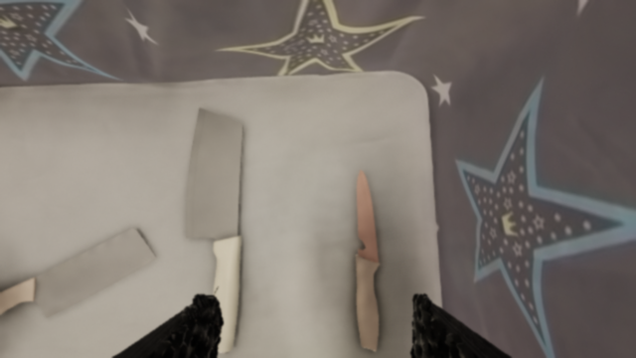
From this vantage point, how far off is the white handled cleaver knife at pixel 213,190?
Roughly 36.8 centimetres from the viewpoint.
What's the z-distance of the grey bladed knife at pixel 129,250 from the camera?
36.5 centimetres or so.
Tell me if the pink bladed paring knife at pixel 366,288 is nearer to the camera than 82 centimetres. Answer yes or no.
Yes
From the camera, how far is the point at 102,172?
37.8 centimetres or so.
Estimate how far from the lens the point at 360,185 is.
I'd estimate 37.1 centimetres.
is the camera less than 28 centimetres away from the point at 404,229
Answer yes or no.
No
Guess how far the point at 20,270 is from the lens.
Approximately 36.9 centimetres.
